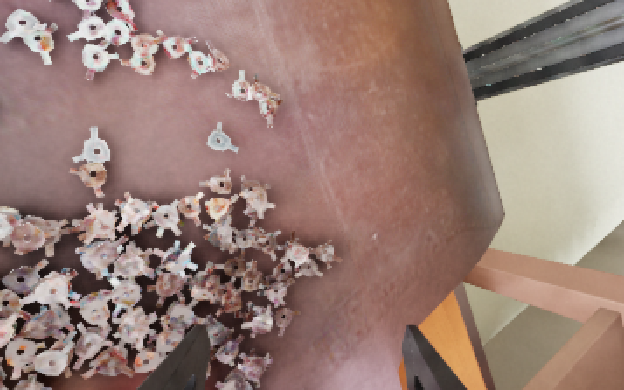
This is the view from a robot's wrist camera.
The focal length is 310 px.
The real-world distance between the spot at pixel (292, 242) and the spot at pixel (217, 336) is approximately 0.054 m.
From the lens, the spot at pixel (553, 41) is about 0.449 m away.
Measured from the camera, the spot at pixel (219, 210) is 0.141 m away.
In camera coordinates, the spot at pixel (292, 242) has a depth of 0.157 m.
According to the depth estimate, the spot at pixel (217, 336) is 0.142 m from the camera.
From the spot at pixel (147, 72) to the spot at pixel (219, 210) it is 0.065 m.
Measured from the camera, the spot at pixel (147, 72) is 0.131 m away.
